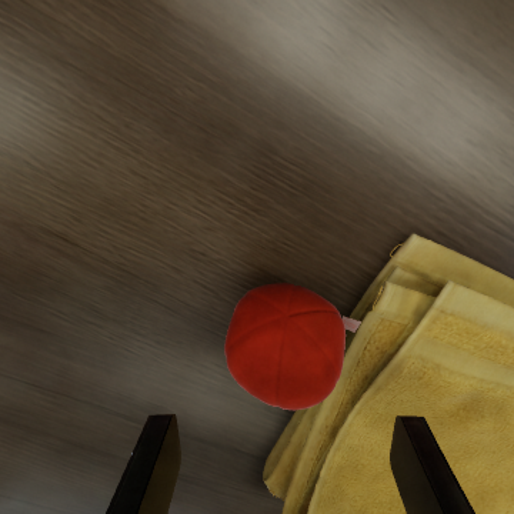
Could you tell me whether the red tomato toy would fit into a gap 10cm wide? yes
